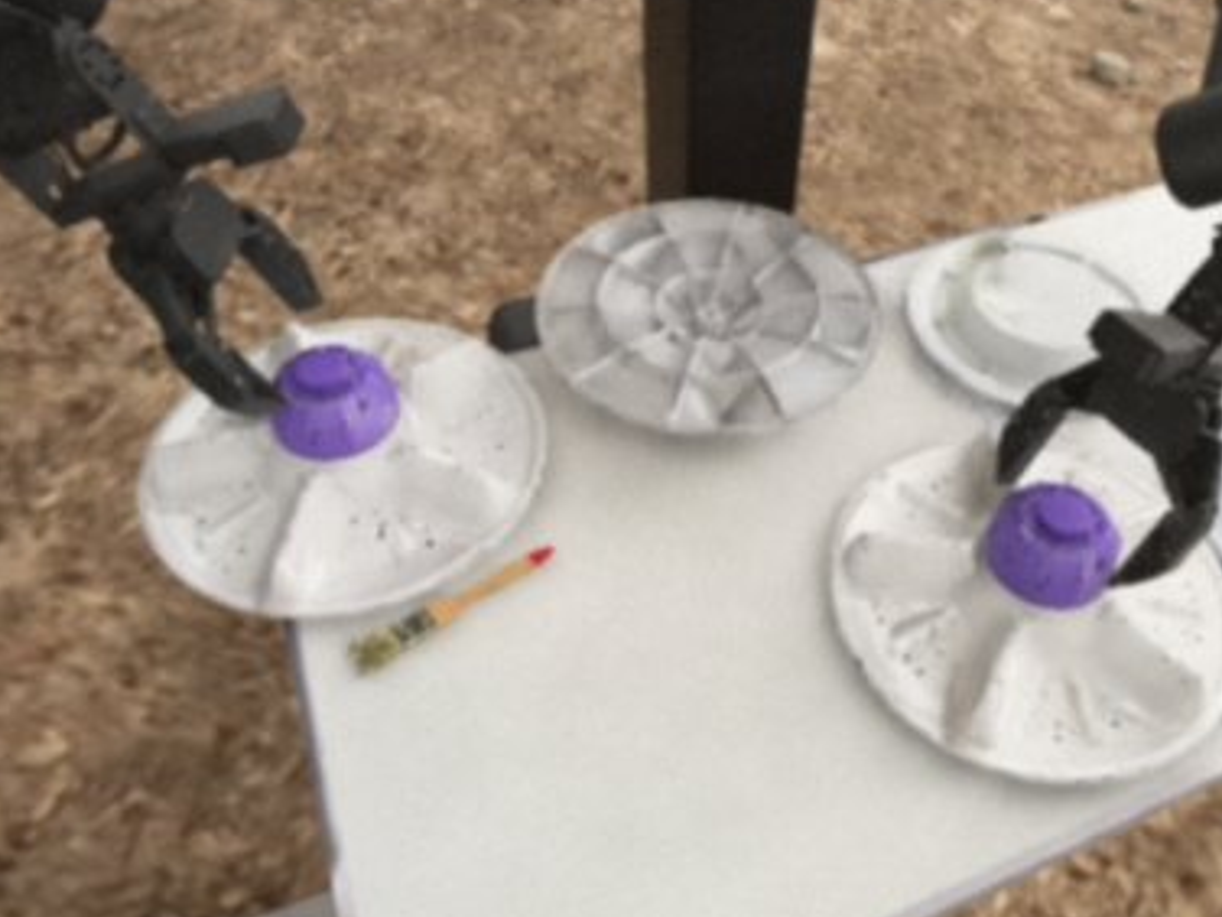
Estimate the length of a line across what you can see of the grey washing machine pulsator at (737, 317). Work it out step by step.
True size ≈ 30.7 cm
Edges: (536, 317), (879, 317)
Apparent size = 879 − 536 = 343 px
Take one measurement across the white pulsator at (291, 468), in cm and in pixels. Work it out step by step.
True size ≈ 31.6 cm
Edges: (139, 468), (541, 468)
Apparent size = 541 − 139 = 402 px
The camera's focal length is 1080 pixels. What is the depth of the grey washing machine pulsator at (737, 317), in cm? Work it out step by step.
Distance = focal length × true size / apparent size = 1080 × 30.7 / 343 = 96.7 cm
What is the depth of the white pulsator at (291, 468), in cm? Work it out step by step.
Distance = focal length × true size / apparent size = 1080 × 31.6 / 402 = 84.9 cm
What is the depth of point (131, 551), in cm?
164.4
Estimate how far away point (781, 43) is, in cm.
117.3
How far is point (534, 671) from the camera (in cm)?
78.1
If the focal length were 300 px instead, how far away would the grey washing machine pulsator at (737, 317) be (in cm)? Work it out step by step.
Distance = focal length × true size / apparent size = 300 × 30.7 / 343 = 26.9 cm
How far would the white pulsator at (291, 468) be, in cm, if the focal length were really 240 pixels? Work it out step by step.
Distance = focal length × true size / apparent size = 240 × 31.6 / 402 = 18.9 cm
